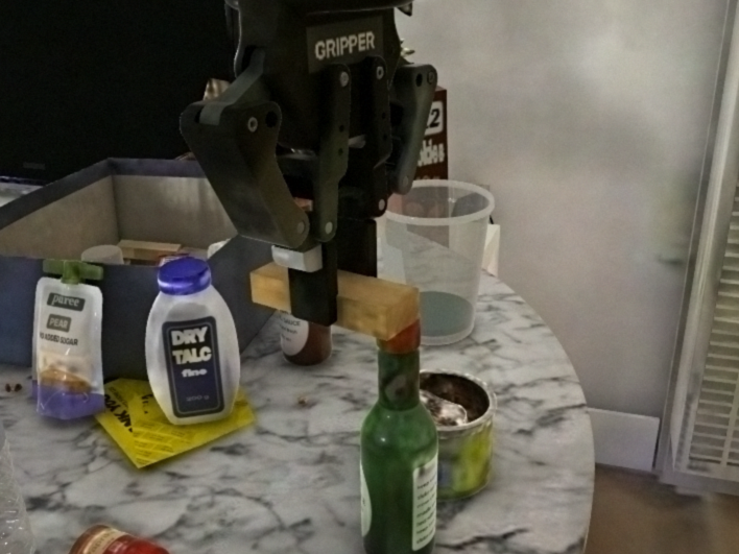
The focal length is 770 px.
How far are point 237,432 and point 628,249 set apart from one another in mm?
1110

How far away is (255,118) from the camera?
254mm

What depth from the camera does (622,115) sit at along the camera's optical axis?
1.432 metres

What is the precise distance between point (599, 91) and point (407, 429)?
1137 mm

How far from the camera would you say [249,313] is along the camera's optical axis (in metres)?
0.759

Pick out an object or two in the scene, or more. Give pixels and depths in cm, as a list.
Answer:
- yellow leaflet (115, 396): 68.4 cm
- yellow packet (151, 426): 63.7 cm
- green bottle (390, 527): 48.0 cm
- white bottle (209, 367): 61.9 cm

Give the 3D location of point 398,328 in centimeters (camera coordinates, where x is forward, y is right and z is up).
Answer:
(31.8, 1.2, -2.1)

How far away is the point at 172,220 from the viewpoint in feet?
3.190

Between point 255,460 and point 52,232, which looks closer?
point 255,460

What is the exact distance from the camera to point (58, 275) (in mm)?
673

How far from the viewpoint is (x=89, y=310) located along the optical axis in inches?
25.11

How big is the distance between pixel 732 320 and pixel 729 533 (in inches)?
18.67

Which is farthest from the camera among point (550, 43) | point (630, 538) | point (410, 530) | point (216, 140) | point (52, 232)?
point (630, 538)

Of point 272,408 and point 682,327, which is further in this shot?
point 682,327

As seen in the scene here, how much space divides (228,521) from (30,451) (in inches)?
7.60

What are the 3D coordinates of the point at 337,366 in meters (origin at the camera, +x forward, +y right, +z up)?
(0.726, -0.030, -0.085)

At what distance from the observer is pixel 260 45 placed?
266 millimetres

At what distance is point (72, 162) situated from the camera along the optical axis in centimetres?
151.6
